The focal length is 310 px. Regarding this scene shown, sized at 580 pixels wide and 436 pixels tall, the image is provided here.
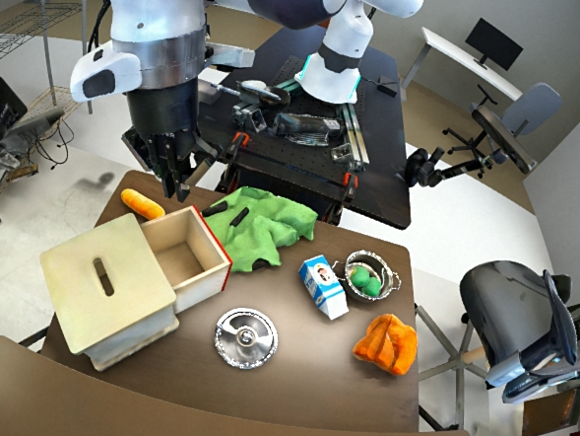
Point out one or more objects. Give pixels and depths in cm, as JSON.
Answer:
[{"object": "green cloth", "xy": [262, 223], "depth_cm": 55.4}, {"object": "green toy", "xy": [368, 284], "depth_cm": 54.0}, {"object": "wooden box", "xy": [122, 262], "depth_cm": 35.8}, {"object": "steel pot lid", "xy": [244, 332], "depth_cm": 44.4}, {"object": "yellow bread roll", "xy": [130, 197], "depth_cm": 51.5}]

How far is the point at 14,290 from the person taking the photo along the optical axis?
93.0 cm

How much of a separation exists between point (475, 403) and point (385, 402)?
1.22 meters

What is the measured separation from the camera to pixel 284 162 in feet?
2.26

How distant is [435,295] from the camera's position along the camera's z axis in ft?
5.01

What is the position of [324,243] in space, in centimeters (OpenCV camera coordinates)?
(6.7, 4.9, 60.6)

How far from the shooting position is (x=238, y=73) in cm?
90.6

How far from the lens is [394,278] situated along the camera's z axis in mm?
601

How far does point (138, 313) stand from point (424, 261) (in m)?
1.64

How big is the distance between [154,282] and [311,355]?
268 millimetres

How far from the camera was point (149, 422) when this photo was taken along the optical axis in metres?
0.24

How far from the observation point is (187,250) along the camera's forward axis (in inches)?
19.96

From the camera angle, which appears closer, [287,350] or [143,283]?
[143,283]

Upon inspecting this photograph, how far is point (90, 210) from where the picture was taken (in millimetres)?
1267

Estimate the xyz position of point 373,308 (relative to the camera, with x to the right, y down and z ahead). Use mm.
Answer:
(154, 166, 547)

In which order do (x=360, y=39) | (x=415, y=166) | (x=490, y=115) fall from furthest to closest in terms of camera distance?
(x=415, y=166), (x=360, y=39), (x=490, y=115)

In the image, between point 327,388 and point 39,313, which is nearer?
point 327,388

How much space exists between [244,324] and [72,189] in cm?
135.0
